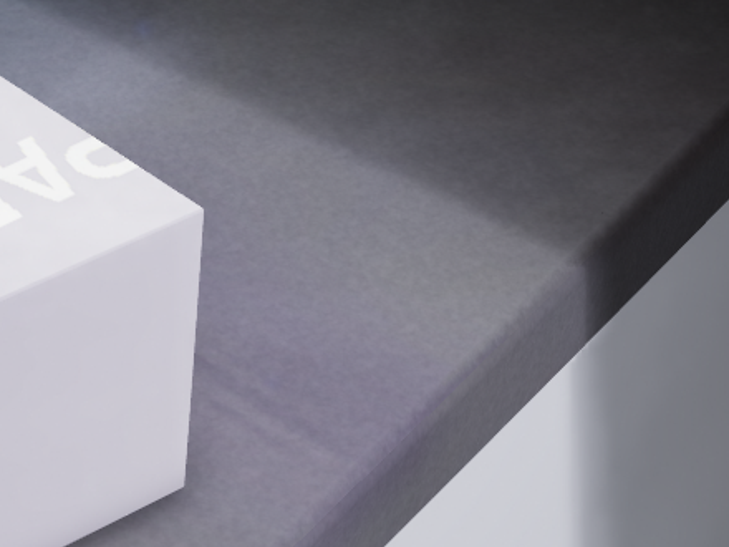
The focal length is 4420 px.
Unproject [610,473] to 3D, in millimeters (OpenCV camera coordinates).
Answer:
(75, 61, 1354)

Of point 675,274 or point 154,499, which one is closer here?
point 154,499

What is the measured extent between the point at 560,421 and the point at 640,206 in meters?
0.07

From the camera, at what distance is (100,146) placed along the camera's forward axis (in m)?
1.10

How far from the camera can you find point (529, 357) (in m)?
1.23

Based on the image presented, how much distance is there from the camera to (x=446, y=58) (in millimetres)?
1312

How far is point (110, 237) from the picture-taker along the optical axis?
3.523 feet

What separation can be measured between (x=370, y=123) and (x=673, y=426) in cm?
17.2

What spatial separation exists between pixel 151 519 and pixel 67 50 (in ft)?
0.68

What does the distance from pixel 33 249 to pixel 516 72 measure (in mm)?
279

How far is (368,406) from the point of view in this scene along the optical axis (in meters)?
1.18

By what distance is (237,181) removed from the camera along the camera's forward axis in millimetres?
1253

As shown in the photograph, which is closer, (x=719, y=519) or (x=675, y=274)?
(x=675, y=274)

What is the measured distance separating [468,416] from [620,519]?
0.19 meters

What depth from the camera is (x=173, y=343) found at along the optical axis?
3.635ft

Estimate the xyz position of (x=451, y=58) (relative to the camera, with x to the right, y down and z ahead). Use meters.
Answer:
(0.026, -0.064, 1.312)

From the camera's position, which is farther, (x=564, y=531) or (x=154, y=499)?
(x=564, y=531)

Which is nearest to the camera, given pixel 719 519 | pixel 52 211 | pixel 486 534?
pixel 52 211

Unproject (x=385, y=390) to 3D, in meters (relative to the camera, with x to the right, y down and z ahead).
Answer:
(0.006, 0.031, 1.186)

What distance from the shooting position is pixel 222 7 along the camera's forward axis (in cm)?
132.1

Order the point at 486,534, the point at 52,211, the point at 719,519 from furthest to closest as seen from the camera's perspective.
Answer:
the point at 719,519
the point at 486,534
the point at 52,211

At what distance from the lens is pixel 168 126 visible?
1.27 m

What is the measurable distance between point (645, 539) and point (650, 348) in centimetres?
9.6
